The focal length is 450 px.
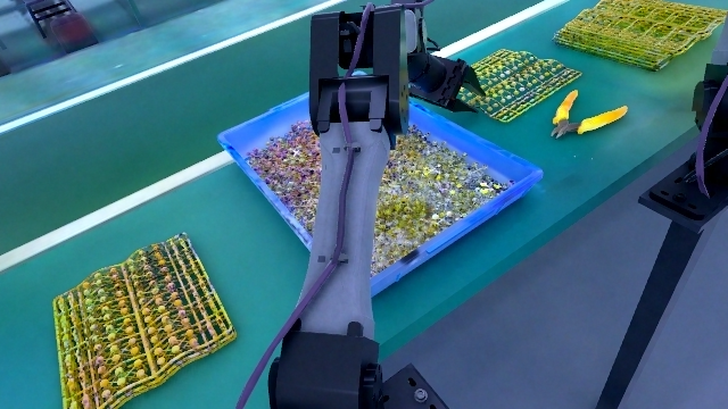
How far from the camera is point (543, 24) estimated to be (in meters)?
1.073

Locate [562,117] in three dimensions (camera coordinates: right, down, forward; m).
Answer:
(0.339, -0.149, 0.768)

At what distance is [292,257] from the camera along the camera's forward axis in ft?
2.130

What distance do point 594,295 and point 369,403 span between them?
1.274 meters

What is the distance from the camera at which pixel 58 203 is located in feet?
2.789

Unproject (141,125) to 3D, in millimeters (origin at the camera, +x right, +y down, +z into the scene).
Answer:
(-510, -181, 1031)

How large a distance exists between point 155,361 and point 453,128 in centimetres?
54.6

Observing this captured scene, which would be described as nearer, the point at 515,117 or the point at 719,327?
the point at 515,117

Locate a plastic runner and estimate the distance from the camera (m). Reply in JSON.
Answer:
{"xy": [117, 357], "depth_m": 0.538}

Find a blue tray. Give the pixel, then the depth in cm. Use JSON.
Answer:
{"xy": [476, 150], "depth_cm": 70.9}

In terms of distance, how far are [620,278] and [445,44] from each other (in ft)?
3.079

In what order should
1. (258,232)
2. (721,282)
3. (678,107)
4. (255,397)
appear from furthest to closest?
(721,282)
(678,107)
(258,232)
(255,397)

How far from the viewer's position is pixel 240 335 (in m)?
0.565

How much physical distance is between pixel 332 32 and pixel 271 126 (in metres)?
0.451

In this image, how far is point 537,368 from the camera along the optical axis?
4.122 ft

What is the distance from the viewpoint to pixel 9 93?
133.0 centimetres

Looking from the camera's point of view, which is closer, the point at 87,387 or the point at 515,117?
the point at 87,387

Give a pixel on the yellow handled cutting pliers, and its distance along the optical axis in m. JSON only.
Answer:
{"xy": [567, 102], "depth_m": 0.787}

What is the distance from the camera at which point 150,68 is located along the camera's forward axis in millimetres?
1288

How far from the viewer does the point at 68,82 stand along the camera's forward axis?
1.318 metres
